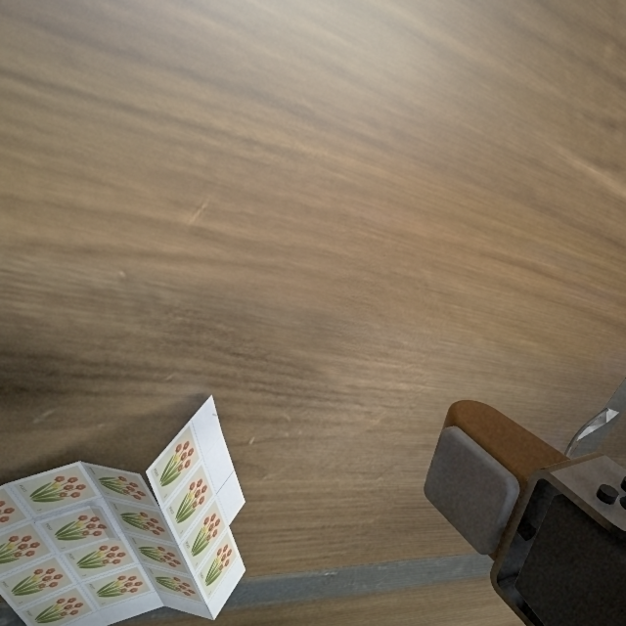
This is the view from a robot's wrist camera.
How long would a straight line from the white postage stamp sheet seen at column 194, row 549 to the point at column 233, row 84 be?
a: 0.331 meters
b: 0.171 meters
Answer:
b
What's the 3D distance the point at column 156, row 189 to the point at column 298, row 388?
a: 0.355 meters
b: 0.192 meters
c: 0.104 meters
Answer:
c
what is distance of the white postage stamp sheet seen at column 194, row 549 to the camera
a: 0.677 meters
b: 0.337 meters
c: 0.477 meters
d: 0.238 meters
Answer:
d
Distance from the point at column 25, row 220 to the point at column 585, row 85?
a: 0.410 meters
b: 0.831 meters
c: 0.202 meters
d: 0.100 meters
Answer:
c
Camera-to-point at column 233, row 84 range?
a: 0.734 meters
b: 0.175 meters
c: 1.502 meters
d: 0.359 meters
Answer:
b
how far away is the point at column 35, row 525 from the camera in this shot
a: 0.144 meters
b: 0.221 meters
Answer:
b
Is the separation between the point at column 156, row 189 and the camera under 0.3 meters?
a: Yes
b: No
Answer:
a
